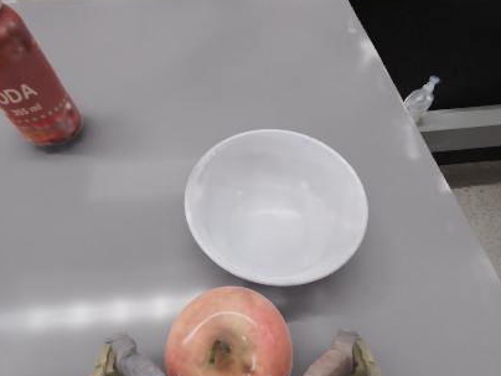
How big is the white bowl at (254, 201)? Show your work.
Real span ≈ 12.9 cm
Edge pixels: (184, 207), (367, 207)
Apparent span = 367 - 184 = 183 px
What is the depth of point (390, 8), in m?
0.670
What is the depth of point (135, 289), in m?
0.228
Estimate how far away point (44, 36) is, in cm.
40.1
